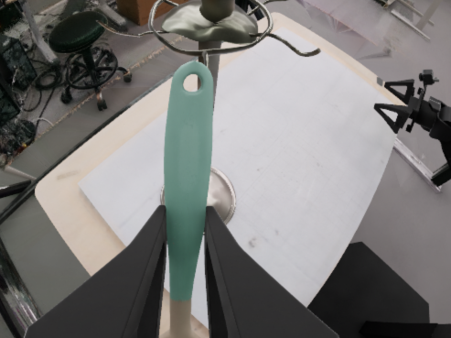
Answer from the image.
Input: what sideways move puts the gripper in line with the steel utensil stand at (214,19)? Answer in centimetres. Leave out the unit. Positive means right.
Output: +1.8
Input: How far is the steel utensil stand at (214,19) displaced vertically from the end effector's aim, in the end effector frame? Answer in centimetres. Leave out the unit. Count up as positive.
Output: +7.0
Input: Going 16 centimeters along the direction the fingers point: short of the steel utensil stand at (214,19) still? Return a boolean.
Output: False
